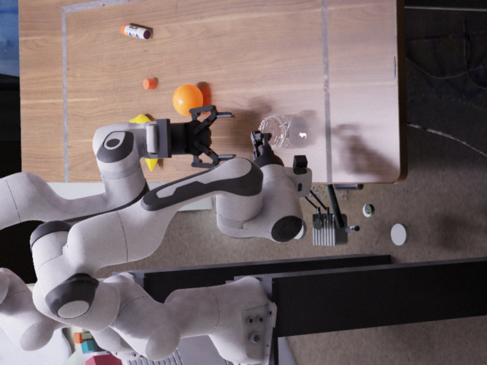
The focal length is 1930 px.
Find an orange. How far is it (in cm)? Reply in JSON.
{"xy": [183, 97], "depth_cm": 464.2}
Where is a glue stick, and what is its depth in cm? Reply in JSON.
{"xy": [139, 34], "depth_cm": 483.8}
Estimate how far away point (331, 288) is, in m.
4.632
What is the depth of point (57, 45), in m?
5.165
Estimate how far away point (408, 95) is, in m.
5.379
